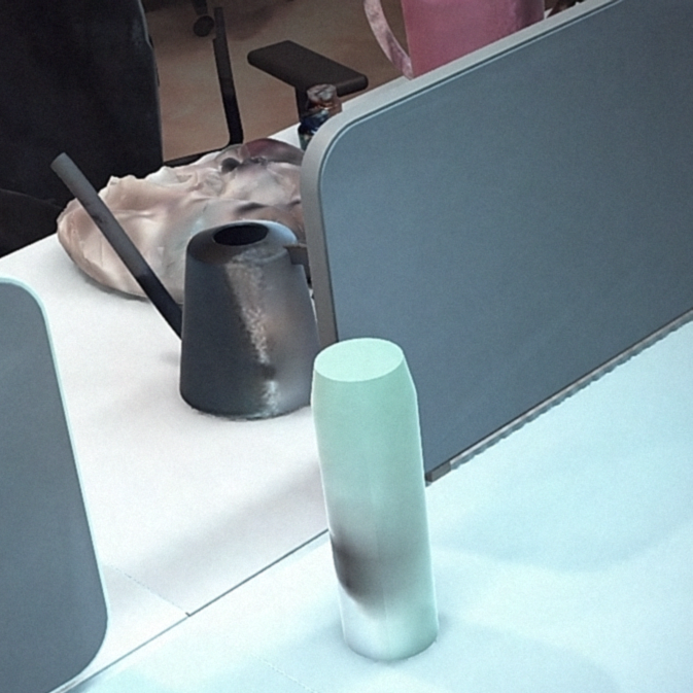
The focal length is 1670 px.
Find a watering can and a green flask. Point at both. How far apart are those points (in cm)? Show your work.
Watering can: pixel (260, 293), depth: about 148.5 cm
Green flask: pixel (371, 599), depth: about 117.9 cm
Gap across the image: about 24.3 cm
Depth gap = 148.5 - 117.9 = 30.6 cm
Straight-line distance = sqrt(gap across the image^2 + depth gap^2) = sqrt(24.3^2 + 30.6^2) = 39.1 cm
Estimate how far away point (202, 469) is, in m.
1.476
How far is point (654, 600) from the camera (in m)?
1.216
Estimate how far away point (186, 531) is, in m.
1.393
